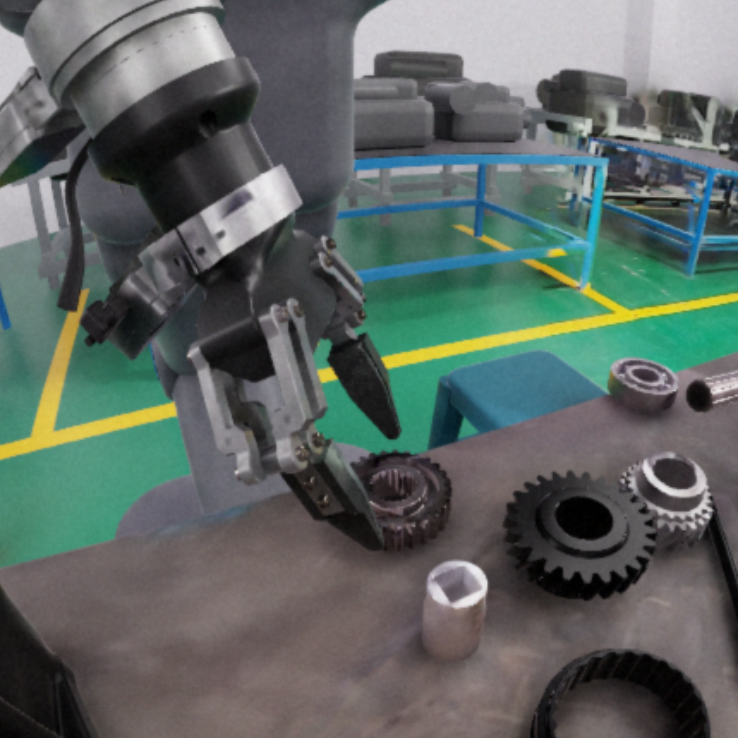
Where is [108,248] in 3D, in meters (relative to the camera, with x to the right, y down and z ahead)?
(-0.193, -0.091, 0.357)

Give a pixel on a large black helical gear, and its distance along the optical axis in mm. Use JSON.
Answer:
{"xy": [615, 544], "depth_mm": 195}

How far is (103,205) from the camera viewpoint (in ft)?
1.03

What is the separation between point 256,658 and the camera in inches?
7.53

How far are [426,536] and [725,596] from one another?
0.15 m

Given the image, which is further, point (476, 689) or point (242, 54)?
point (242, 54)

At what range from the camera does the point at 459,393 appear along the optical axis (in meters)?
0.88

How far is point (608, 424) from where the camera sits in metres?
0.32

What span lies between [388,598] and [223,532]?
0.300 feet

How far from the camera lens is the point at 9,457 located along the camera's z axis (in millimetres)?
1474

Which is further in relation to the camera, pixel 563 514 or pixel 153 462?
pixel 153 462

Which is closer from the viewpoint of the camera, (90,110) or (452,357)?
(90,110)

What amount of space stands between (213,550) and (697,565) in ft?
0.79

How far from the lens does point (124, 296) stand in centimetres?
20.6

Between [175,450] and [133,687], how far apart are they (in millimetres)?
1399

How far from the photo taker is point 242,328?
0.17 m

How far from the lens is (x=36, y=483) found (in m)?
1.37

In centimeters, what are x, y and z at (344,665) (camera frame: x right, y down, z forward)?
(-1.2, 11.6, 18.8)
